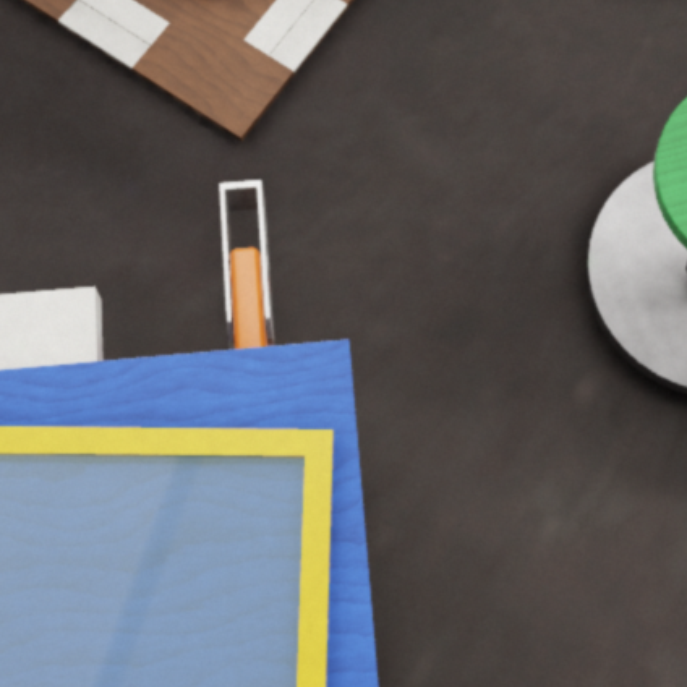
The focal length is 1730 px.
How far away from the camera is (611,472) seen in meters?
0.623

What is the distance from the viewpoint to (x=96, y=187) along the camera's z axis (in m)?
0.660

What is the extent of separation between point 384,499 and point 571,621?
77 millimetres

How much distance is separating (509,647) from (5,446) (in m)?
0.195

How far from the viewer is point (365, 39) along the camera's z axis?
2.219 ft

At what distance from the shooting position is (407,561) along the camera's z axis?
0.615 m

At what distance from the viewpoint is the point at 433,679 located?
23.73 inches

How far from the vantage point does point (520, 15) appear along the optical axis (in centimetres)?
67.8

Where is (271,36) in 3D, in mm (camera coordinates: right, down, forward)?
(-28, -120, 672)

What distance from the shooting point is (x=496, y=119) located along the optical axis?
665mm

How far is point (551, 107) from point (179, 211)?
14.9 centimetres

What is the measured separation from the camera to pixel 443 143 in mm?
662

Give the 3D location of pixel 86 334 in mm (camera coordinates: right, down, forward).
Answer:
(-77, -3, 527)

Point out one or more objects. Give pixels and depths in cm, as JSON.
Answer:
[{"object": "pane", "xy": [180, 660], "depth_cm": 49.4}, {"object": "orange block", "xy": [247, 308], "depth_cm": 57.4}]
